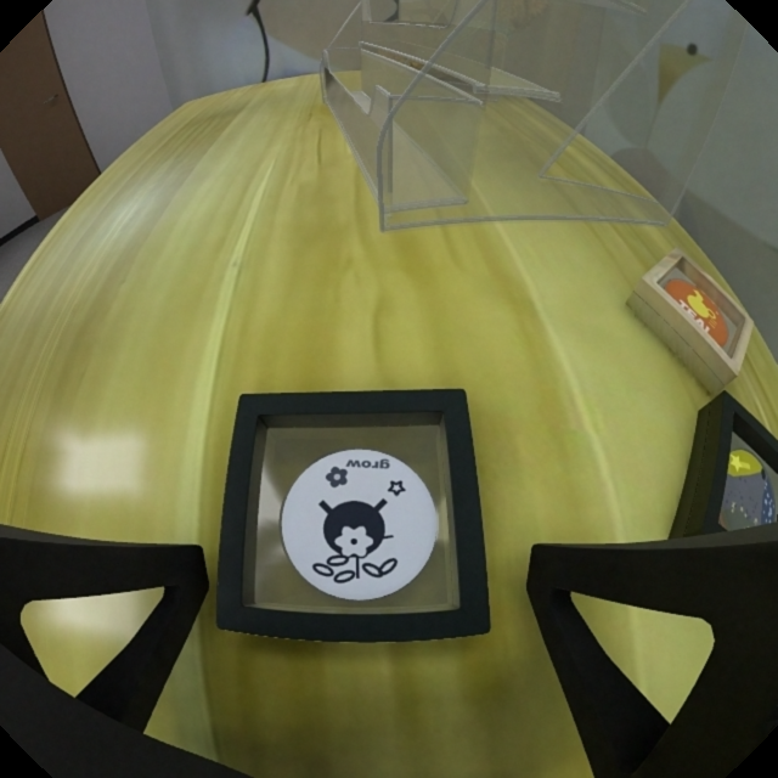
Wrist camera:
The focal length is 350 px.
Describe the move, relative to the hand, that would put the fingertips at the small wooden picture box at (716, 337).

17.4 cm right, 7.5 cm up and 4.3 cm forward

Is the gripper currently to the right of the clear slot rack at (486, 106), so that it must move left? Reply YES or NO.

NO

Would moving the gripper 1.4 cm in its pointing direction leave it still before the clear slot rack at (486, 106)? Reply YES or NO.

YES

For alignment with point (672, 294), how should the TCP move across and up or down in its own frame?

15.4 cm right and 9.8 cm up

